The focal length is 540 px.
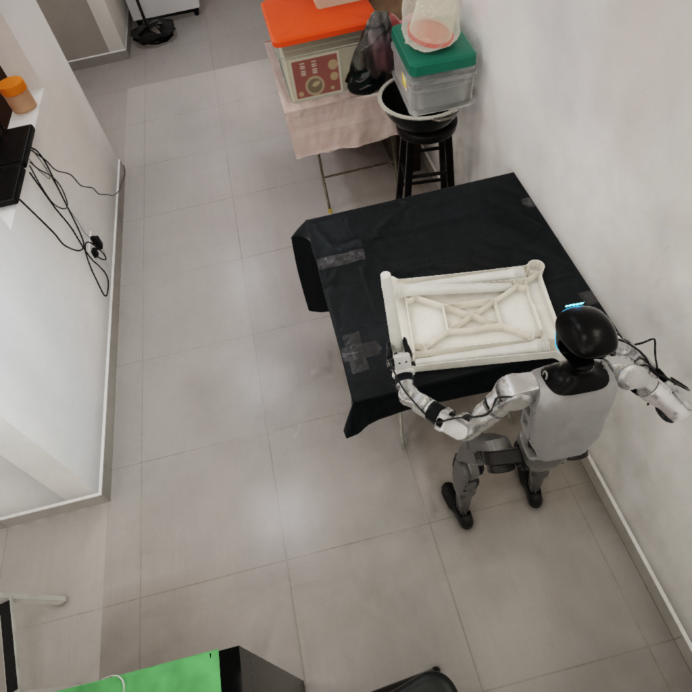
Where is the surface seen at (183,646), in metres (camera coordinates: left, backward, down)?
(0.619, -2.072, 1.145)

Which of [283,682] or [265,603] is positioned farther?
[265,603]

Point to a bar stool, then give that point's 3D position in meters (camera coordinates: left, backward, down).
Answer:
(440,135), at (-0.449, -2.573, -0.996)

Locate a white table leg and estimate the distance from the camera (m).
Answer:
(395, 324), 1.571 m

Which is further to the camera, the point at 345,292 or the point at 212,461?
the point at 212,461

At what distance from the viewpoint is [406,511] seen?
2.28m

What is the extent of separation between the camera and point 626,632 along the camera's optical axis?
6.378 ft

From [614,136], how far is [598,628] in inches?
65.93

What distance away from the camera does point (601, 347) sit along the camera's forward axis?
3.832ft

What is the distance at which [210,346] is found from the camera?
2922 millimetres

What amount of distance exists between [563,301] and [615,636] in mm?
1210

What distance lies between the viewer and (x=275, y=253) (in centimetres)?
329.1

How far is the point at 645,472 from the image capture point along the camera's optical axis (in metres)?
1.86

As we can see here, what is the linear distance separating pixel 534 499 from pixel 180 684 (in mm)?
1504

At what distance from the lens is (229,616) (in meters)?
2.12

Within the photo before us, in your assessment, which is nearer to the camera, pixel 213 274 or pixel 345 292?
pixel 345 292

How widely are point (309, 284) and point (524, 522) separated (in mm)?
1416

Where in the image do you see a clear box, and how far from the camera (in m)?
(453, 96), 2.408 m

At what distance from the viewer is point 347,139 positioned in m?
2.95

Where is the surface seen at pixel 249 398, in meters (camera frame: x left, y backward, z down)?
(0.478, -2.699, 0.260)
